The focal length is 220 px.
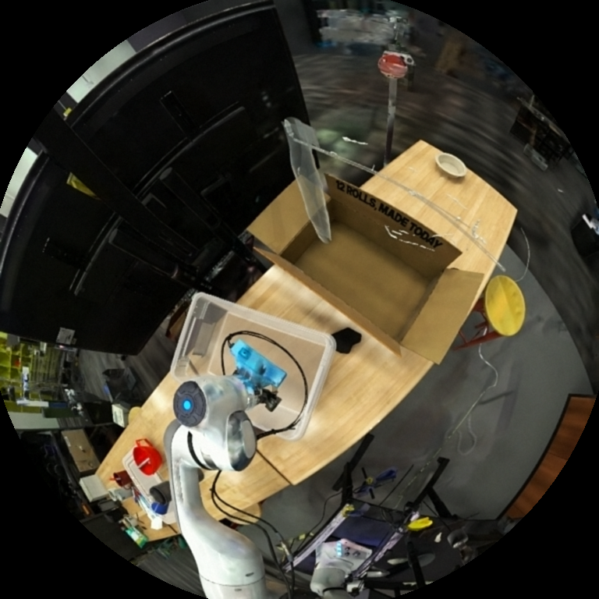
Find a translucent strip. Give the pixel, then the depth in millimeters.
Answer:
(317, 209), 511 millimeters

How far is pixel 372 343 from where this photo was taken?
1.938ft

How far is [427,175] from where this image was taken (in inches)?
27.36

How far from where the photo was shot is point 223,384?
31.8 cm

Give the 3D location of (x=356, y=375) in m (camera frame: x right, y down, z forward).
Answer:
(0.162, 0.218, 0.577)

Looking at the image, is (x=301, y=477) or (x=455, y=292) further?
(x=301, y=477)

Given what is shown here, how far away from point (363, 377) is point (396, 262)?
1.208 feet

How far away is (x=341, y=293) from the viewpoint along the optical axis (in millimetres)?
642

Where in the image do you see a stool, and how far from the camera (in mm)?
(509, 308), 750 mm

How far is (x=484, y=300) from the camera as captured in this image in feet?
2.649

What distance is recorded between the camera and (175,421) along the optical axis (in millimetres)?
314

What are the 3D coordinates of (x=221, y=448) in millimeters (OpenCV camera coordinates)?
(-119, 228, 259)

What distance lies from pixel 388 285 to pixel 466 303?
264 mm

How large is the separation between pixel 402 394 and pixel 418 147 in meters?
1.061

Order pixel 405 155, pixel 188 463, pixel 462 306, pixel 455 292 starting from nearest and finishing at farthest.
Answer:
pixel 188 463, pixel 462 306, pixel 455 292, pixel 405 155

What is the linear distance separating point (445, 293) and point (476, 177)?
2.488 feet

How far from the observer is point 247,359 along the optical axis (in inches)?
17.47

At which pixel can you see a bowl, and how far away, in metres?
[454,165], 0.671 metres

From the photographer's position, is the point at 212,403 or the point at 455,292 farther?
the point at 455,292

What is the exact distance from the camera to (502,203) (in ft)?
1.942
